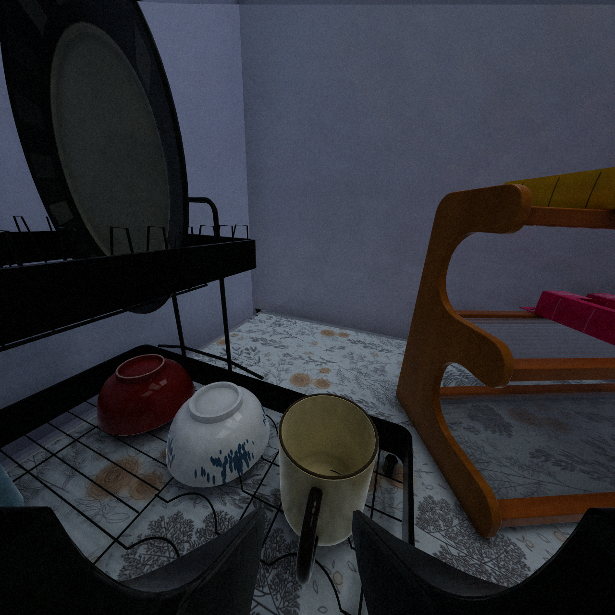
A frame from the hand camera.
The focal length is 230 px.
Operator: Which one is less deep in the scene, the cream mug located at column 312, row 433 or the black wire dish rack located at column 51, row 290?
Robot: The black wire dish rack is nearer.
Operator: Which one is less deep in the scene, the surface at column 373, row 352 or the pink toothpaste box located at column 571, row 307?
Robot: The pink toothpaste box located at column 571, row 307 is nearer.
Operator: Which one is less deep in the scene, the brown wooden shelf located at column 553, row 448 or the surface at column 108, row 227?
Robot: The surface at column 108, row 227 is nearer.
